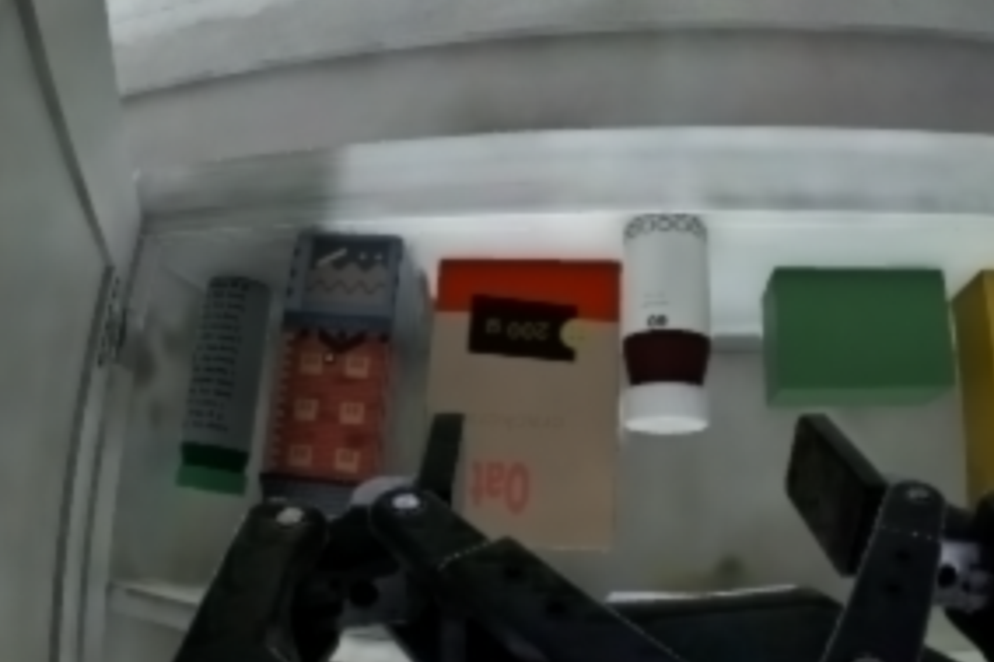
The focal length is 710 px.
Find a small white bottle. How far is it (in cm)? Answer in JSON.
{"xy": [684, 352], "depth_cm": 35.3}
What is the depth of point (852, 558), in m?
0.126
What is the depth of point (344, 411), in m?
0.393
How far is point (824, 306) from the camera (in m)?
0.420
